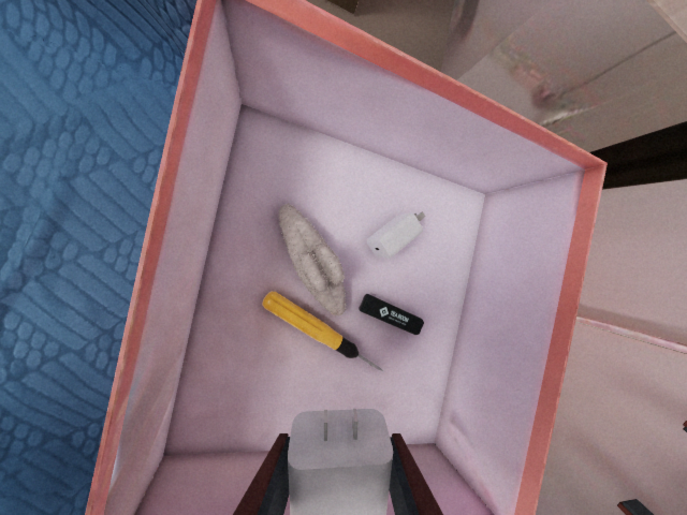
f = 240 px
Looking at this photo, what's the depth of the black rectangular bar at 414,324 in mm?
~269 mm
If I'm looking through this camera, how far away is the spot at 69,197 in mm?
~189 mm
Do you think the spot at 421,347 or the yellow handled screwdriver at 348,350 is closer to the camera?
the yellow handled screwdriver at 348,350
